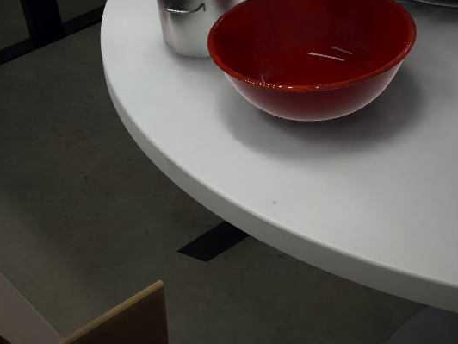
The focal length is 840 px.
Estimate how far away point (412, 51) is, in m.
0.726
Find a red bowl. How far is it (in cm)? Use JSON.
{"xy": [270, 50], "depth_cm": 72.5}
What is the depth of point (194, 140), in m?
0.659
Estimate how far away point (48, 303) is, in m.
1.502
